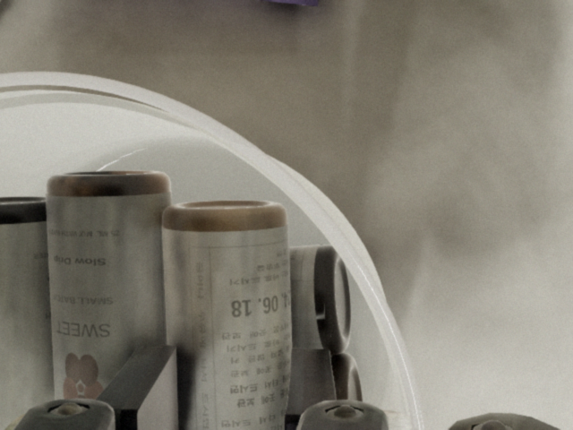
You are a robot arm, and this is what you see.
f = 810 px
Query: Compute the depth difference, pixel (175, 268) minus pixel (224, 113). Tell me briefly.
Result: Looks like -4.4 cm.
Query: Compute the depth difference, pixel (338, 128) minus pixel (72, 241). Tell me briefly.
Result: Looks like 3.6 cm.
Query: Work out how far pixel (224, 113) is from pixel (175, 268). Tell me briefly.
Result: ~5.5 cm
